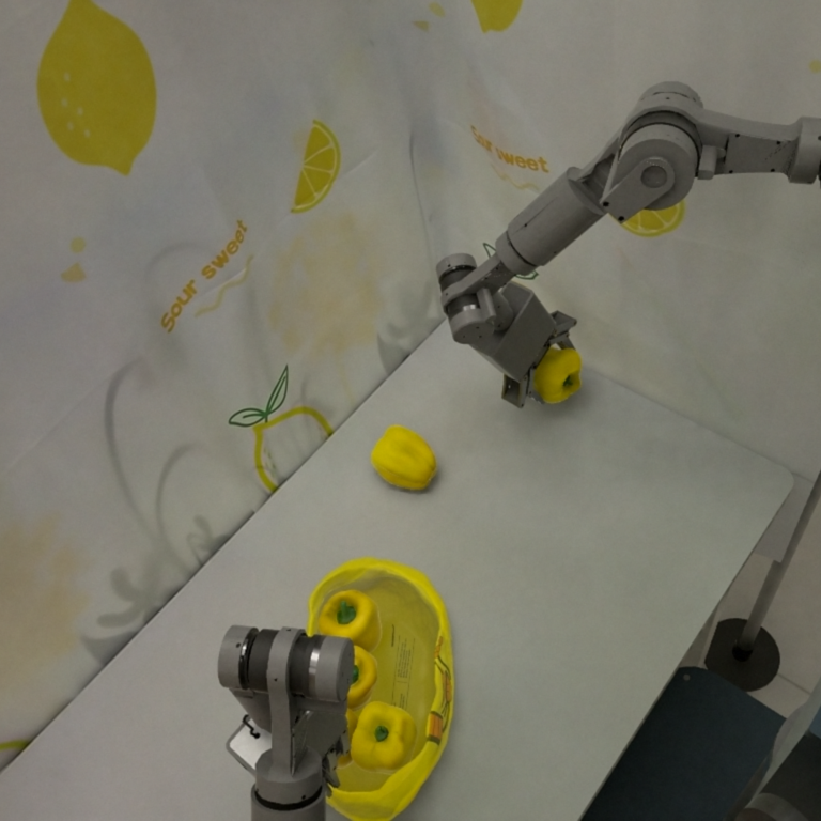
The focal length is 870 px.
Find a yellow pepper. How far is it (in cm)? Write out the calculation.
Location: (399, 445)
Endpoints: (378, 441), (432, 477)
Size in the image = √((432 − 378)² + (477 − 441)²) = 65 px
Physical size ≈ 9.3 cm
Distance from the camera = focal length × physical size ÷ size in the image = 870 × 9.3 ÷ 65 = 124.5 cm
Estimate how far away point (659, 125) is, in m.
0.687
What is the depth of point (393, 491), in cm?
123.2
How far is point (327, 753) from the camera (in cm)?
83.2
